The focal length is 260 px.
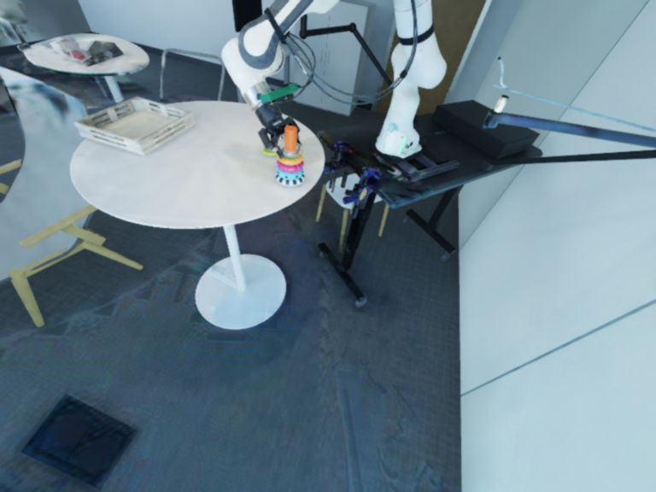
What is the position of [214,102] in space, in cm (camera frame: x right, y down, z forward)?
(-57.3, -72.5, 133.8)

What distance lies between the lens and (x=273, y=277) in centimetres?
193.0

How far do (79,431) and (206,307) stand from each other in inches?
30.44

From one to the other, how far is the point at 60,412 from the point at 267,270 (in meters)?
1.26

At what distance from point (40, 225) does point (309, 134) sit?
1697 millimetres

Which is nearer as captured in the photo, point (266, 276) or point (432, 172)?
point (432, 172)

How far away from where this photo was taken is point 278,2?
0.66 meters

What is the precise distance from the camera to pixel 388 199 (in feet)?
3.50

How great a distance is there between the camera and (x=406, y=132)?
3.701 feet

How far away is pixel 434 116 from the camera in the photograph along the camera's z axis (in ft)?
5.35

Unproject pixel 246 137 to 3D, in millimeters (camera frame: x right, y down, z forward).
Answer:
(-356, -475, 1153)

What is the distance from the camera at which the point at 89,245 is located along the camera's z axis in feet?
5.07

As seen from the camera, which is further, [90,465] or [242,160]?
[90,465]

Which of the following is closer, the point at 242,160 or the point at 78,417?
the point at 242,160

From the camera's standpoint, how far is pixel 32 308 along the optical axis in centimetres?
143.4

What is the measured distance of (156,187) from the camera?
87.1 cm

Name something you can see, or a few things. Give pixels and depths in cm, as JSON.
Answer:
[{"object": "wooden tray box", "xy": [148, 131], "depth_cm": 108.3}]

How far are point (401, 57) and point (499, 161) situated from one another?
64.4 cm
